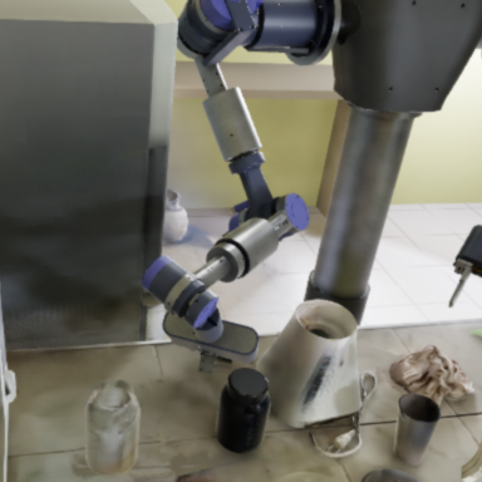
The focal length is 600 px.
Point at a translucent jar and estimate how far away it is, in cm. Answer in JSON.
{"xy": [119, 426], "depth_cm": 88.3}
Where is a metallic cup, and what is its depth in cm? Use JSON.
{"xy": [421, 409], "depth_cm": 99.6}
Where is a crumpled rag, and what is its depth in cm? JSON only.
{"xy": [417, 369], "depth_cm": 115.4}
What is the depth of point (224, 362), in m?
1.170
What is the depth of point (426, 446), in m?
0.972
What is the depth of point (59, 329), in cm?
125.2
